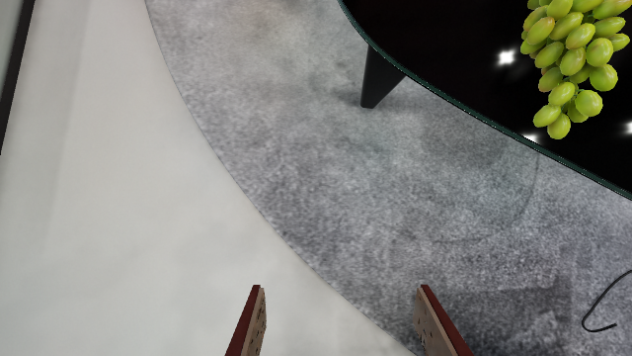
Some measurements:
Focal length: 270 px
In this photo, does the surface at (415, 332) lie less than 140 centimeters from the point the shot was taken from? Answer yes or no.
yes
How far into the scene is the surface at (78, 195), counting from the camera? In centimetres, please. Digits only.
72.1
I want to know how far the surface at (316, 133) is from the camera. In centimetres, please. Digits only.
74.2
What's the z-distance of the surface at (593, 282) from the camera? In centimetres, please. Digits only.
66.7
